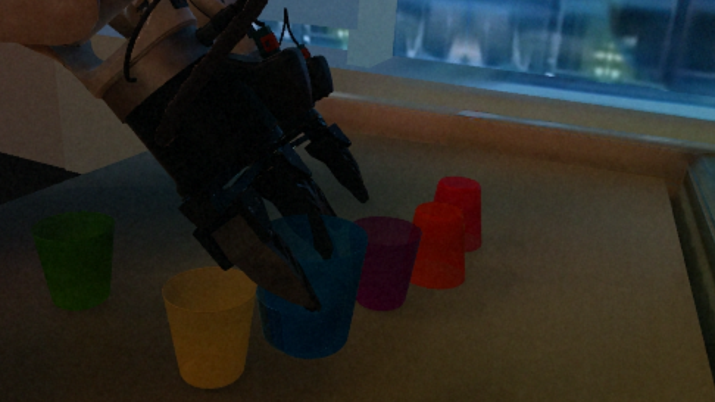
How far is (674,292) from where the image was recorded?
2.477 feet

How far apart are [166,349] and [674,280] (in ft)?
1.975

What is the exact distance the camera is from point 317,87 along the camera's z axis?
62.1 centimetres

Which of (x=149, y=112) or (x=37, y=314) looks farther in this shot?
(x=37, y=314)

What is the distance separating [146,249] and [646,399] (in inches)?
22.52

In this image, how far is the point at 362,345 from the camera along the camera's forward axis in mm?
612

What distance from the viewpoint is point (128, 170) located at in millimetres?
1062

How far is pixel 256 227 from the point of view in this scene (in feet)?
1.204

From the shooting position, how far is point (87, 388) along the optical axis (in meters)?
0.529

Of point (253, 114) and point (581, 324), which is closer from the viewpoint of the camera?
point (253, 114)

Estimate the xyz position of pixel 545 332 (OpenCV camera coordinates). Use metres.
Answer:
(0.193, 0.135, 0.654)

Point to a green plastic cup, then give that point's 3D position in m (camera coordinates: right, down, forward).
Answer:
[81,248], at (-0.265, 0.045, 0.609)

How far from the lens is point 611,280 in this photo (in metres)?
0.775

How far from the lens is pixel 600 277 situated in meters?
0.781

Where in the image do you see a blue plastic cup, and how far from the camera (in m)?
[340,276], 0.413 m

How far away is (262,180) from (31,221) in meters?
0.523

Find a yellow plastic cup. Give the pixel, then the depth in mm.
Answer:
[211, 349], 514 mm

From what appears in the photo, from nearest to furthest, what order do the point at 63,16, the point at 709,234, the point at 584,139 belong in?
the point at 63,16, the point at 709,234, the point at 584,139

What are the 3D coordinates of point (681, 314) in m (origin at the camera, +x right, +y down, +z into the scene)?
(0.359, 0.125, 0.706)

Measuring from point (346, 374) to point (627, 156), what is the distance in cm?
88.5
